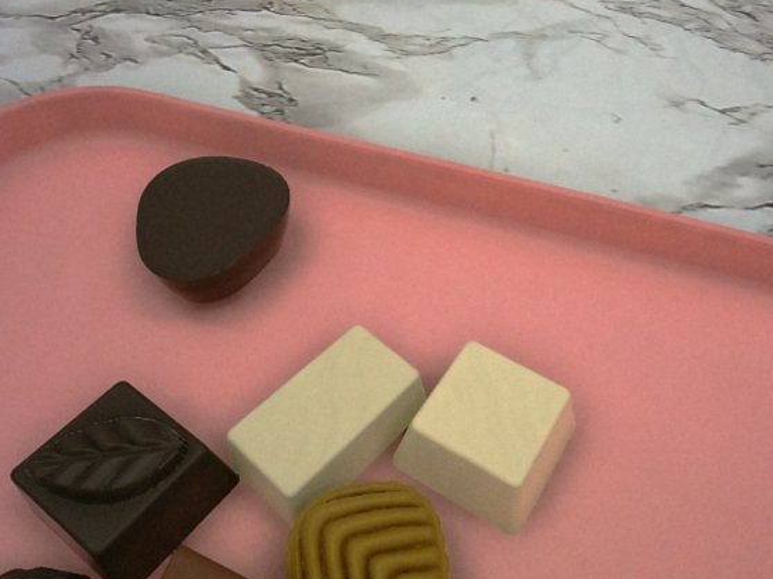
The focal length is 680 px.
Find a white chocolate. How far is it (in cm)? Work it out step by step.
Pixel: (294, 425)
Endpoints: (252, 488), (404, 360)
Apparent span = sqrt((404 - 252)^2 + (488 - 360)^2) = 199 px
Physical span: about 3.7 cm
Depth = focal length * physical span / apparent span = 680 * 3.7 / 199 = 12.6 cm
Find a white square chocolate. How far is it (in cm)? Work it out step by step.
Pixel: (498, 437)
Endpoints: (452, 501), (524, 367)
Apparent span = sqrt((524 - 452)^2 + (501 - 367)^2) = 152 px
Physical span: about 2.9 cm
Depth = focal length * physical span / apparent span = 680 * 2.9 / 152 = 13.0 cm
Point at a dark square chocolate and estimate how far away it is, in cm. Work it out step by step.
Pixel: (89, 468)
Endpoints: (65, 425), (183, 539)
Apparent span = sqrt((183 - 65)^2 + (539 - 425)^2) = 164 px
Physical span: about 2.9 cm
Depth = focal length * physical span / apparent span = 680 * 2.9 / 164 = 12.0 cm
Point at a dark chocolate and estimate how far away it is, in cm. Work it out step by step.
Pixel: (193, 222)
Endpoints: (135, 229), (286, 229)
Apparent span = 286 - 135 = 151 px
Physical span: about 3.2 cm
Depth = focal length * physical span / apparent span = 680 * 3.2 / 151 = 14.4 cm
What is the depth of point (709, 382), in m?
0.150
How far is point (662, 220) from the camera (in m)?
0.162
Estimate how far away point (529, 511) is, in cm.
12.9
